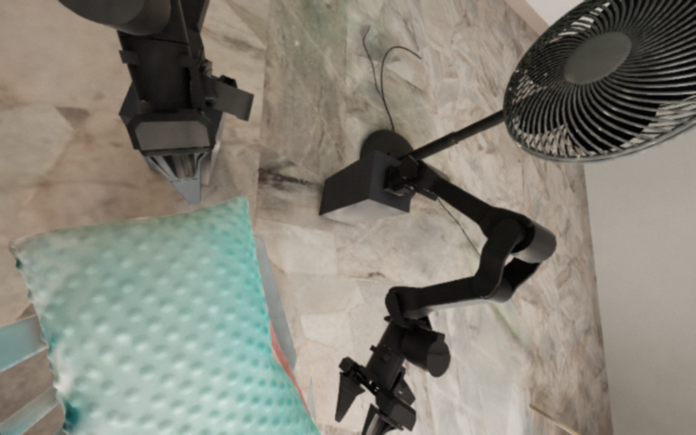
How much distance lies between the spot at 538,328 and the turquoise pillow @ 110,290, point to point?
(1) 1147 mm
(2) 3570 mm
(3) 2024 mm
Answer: (3)
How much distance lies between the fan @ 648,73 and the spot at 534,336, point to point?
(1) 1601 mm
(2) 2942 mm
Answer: (1)
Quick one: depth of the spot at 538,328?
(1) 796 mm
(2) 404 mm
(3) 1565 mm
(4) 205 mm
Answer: (3)
